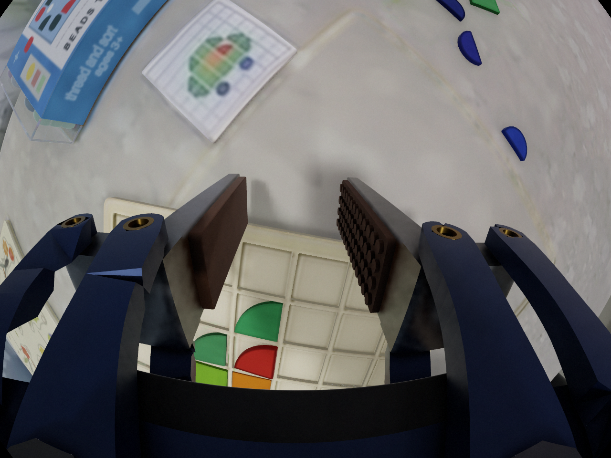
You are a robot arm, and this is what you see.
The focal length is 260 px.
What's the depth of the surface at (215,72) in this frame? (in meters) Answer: 0.12 m
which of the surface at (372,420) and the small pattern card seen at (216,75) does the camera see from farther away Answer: The small pattern card seen at (216,75)
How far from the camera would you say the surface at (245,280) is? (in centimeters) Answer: 14 cm
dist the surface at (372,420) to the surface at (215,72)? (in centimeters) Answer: 15 cm
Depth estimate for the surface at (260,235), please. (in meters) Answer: 0.13 m
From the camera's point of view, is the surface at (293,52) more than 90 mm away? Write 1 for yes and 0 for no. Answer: 1
